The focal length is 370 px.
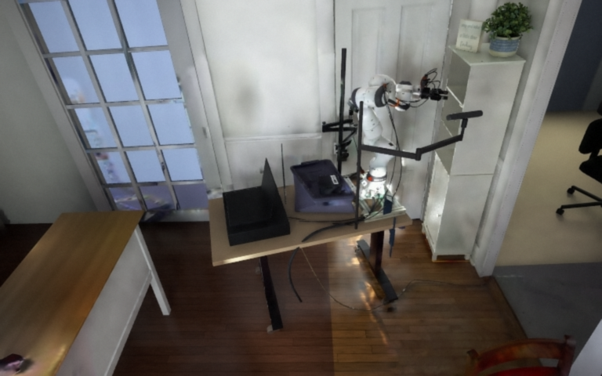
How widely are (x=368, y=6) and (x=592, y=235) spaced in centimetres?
269.1

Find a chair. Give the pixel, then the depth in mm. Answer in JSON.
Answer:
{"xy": [558, 347], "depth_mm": 1407}

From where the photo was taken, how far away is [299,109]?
287.6 cm

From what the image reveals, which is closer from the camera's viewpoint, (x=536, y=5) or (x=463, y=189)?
(x=536, y=5)

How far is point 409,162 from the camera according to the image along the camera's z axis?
121.59 inches

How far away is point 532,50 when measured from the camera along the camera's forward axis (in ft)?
6.76

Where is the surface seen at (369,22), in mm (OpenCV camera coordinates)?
(455, -1100, 2464)

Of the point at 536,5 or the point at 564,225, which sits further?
the point at 564,225

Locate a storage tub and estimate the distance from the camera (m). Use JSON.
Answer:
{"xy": [305, 202], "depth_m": 2.329}

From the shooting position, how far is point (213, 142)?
3.04 metres

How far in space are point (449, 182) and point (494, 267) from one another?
80.8 centimetres

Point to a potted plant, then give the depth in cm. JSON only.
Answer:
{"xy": [509, 46], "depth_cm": 208.6}

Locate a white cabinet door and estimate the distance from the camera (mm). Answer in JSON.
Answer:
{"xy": [429, 227], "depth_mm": 3086}

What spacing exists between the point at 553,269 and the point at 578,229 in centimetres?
65.6

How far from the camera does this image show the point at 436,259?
3.00m

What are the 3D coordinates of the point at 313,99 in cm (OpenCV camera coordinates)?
(9.3, -67.2, 283.0)

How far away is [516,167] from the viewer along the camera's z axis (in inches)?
90.67

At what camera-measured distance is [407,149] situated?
3.02 metres

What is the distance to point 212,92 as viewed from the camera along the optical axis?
9.193 ft

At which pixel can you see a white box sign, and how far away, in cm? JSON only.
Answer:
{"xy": [467, 29], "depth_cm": 223.1}

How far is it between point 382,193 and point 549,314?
4.792 feet

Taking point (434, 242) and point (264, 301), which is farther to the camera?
point (434, 242)
